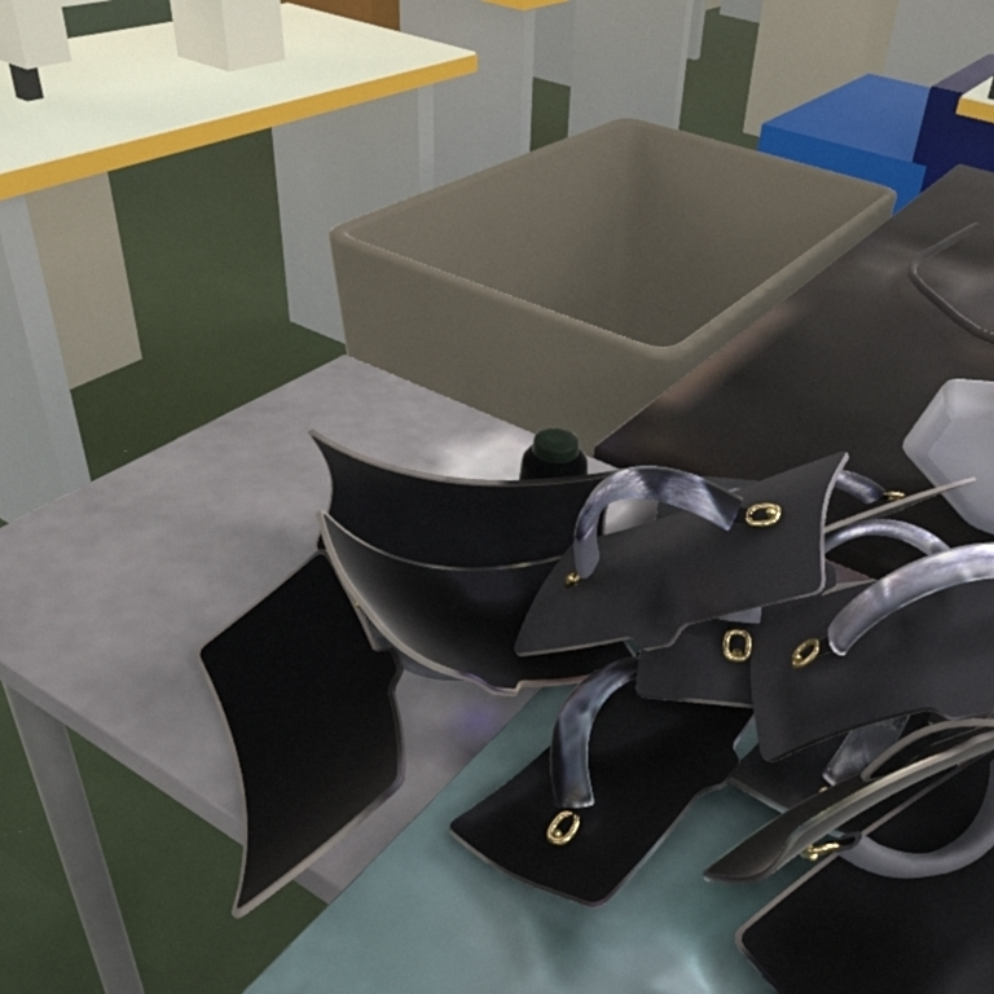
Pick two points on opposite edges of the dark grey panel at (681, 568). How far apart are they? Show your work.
Real size ≈ 10.1 cm
Opposite edges: (674, 469), (686, 626)
Apparent size = √((686 - 674)² + (626 - 469)²) = 157 px
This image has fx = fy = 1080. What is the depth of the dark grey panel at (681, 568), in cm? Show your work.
Depth = focal length · real size / apparent size = 1080 · 10.1 / 157 = 69.5 cm
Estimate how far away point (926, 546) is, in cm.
87.6
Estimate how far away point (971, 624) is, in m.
0.638
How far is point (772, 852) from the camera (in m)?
0.596
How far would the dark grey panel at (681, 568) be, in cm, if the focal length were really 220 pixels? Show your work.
Depth = focal length · real size / apparent size = 220 · 10.1 / 157 = 14.2 cm
